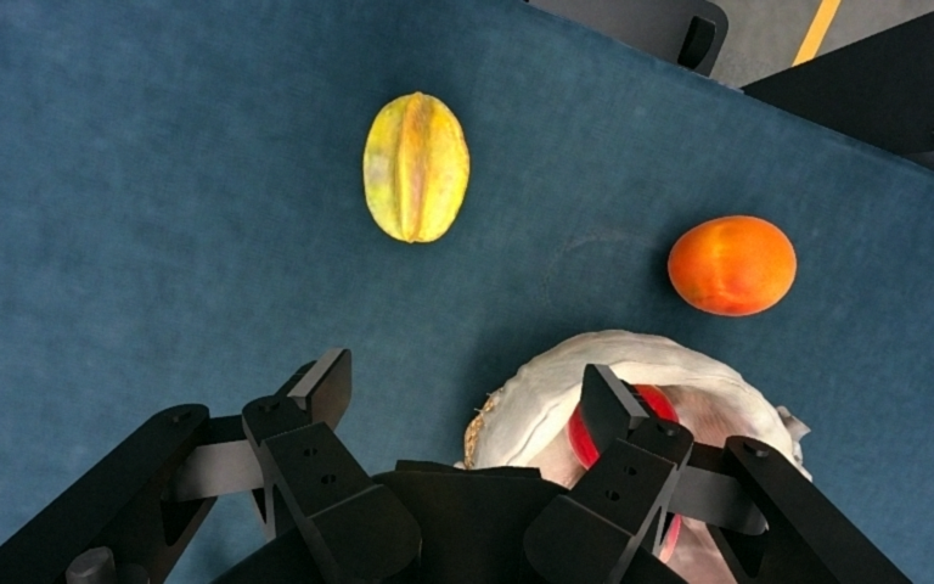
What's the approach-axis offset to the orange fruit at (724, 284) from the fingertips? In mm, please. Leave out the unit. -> 123
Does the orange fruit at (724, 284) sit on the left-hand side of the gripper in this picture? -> no
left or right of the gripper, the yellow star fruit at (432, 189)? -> left
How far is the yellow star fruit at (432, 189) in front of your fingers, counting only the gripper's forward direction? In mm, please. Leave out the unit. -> 125
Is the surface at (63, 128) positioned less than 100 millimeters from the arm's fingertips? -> no
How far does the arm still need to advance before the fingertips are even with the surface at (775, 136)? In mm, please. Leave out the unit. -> 197
